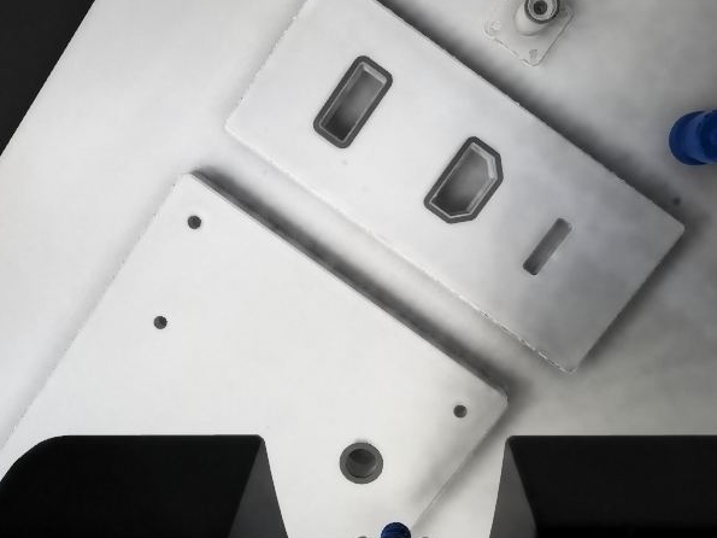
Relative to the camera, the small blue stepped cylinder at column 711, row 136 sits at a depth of sixteen centimetres.
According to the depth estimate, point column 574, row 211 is seventeen centimetres from the camera.
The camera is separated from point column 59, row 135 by nineteen centimetres.
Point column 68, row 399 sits nineteen centimetres from the camera.
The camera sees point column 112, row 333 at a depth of eighteen centimetres.
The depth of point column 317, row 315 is eighteen centimetres.
